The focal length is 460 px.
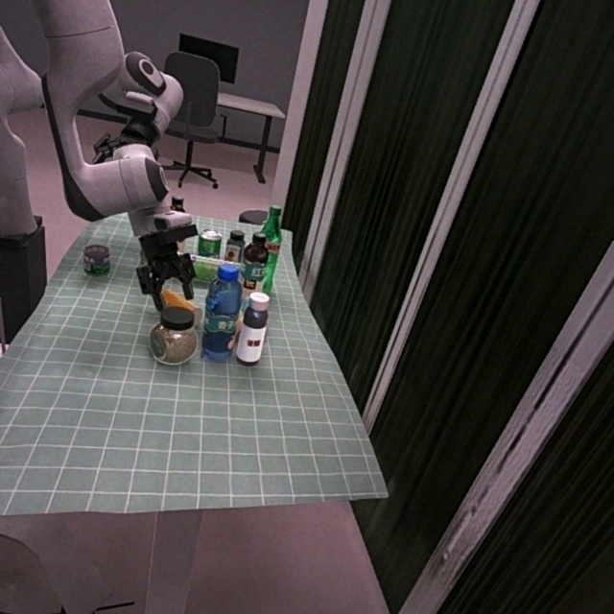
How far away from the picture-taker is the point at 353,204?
5.154 feet

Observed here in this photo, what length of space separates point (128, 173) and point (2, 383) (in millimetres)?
419

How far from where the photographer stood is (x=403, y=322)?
1.315 meters

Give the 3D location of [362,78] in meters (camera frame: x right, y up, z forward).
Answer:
(0.175, 0.725, 1.462)

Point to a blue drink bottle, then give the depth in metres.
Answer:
[221, 300], 0.871 metres

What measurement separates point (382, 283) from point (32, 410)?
100.0 cm

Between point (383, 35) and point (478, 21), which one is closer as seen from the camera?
point (478, 21)

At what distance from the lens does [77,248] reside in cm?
121.9

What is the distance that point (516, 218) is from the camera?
3.141 feet

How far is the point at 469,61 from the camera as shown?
111.1 cm

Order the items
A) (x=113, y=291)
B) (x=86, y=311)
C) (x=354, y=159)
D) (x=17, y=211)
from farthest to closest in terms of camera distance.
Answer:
(x=354, y=159) > (x=17, y=211) > (x=113, y=291) > (x=86, y=311)

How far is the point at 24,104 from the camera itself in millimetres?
1085

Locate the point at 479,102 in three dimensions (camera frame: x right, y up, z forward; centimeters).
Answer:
(39.9, 47.5, 107.0)

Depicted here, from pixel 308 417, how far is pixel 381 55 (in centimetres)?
115.2

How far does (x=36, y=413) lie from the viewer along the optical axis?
2.379 ft

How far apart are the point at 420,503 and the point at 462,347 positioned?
43.4cm

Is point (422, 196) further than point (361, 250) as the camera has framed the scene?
No

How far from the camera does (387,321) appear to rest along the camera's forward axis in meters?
1.414
